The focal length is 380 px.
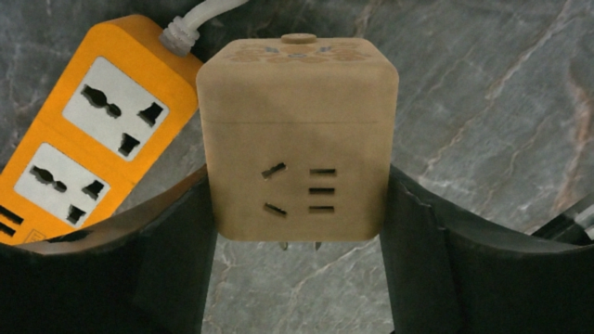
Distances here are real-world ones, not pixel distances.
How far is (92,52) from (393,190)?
0.409 feet

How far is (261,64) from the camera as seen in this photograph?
10.2 centimetres

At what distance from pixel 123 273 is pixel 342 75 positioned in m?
0.069

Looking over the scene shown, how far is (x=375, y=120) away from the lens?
0.342 feet

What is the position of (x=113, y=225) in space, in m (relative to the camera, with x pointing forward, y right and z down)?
(0.084, -0.040, 0.013)

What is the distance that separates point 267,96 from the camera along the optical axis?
10.2 cm

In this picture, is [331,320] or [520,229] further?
[331,320]

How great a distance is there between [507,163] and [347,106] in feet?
0.449

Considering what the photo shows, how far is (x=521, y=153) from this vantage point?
0.196 meters

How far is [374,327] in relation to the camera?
0.256m

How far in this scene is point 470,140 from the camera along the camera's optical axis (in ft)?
0.635

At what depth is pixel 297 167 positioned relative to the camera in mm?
111

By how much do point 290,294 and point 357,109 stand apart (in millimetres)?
173

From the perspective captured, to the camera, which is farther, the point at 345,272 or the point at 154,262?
the point at 345,272

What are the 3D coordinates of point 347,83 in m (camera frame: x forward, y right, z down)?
(0.100, 0.013, -0.022)

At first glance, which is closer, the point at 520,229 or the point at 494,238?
the point at 494,238

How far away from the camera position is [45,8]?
0.170 metres
